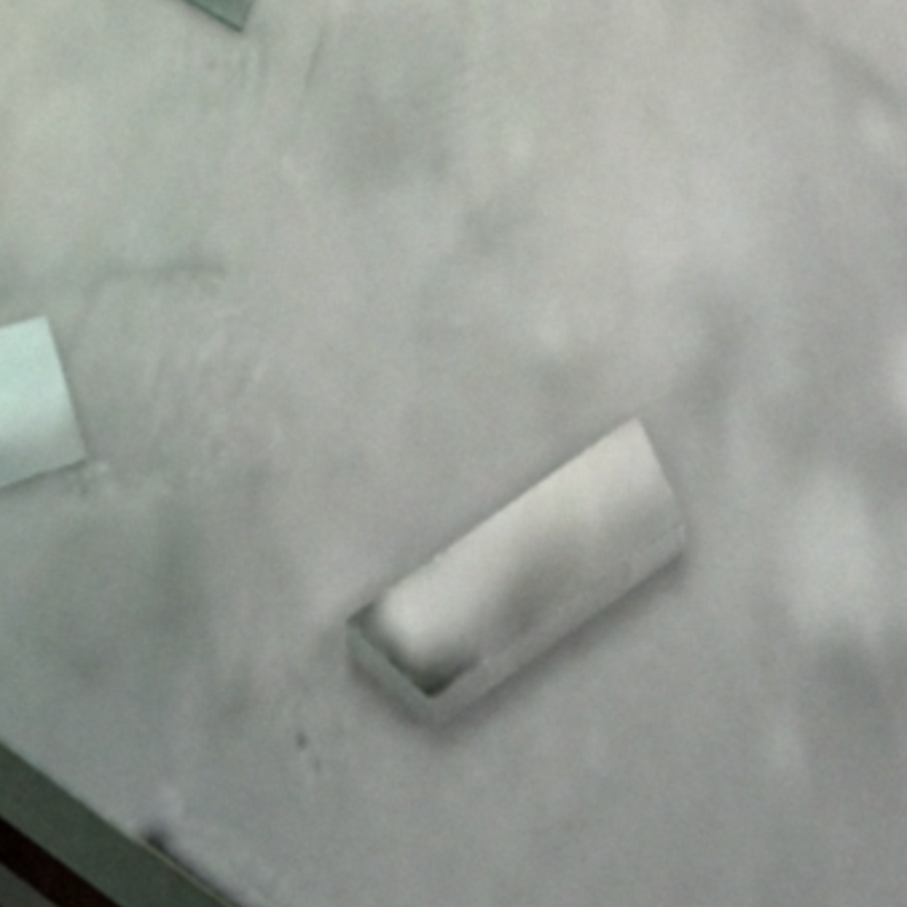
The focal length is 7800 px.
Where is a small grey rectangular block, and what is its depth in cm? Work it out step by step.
Pixel: (548, 554)
Edges: (379, 681), (665, 479)
Span in the image = √((665 − 379)² + (681 − 479)²) = 350 px
Actual span ≈ 16.6 cm
Distance = focal length × actual span / span in the image = 7800 × 16.6 / 350 = 369.9 cm
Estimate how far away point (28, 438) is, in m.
3.73
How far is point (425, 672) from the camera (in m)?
3.63
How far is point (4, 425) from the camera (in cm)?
373.3
